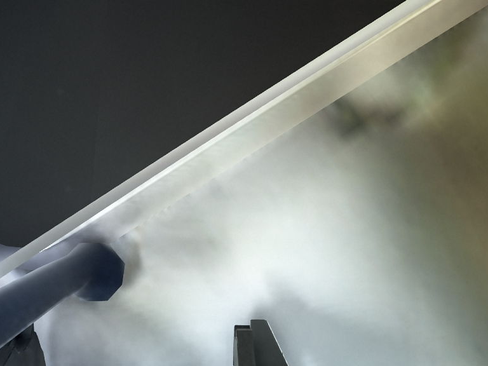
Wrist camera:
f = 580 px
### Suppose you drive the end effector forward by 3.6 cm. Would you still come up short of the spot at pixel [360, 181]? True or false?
False.

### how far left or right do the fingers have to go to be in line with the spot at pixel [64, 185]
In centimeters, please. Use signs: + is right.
-1.5

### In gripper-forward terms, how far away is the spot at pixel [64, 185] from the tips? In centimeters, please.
2.2

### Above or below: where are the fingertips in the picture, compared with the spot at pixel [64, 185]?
Below.

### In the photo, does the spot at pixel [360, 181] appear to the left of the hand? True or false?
False.

